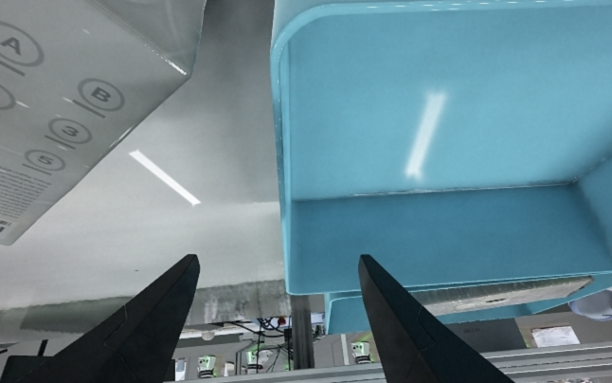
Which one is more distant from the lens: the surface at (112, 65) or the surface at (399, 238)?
the surface at (399, 238)

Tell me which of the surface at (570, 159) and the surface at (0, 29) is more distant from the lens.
the surface at (570, 159)

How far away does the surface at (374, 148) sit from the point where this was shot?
roughly 248 millimeters

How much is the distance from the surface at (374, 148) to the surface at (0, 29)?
roughly 221 millimeters

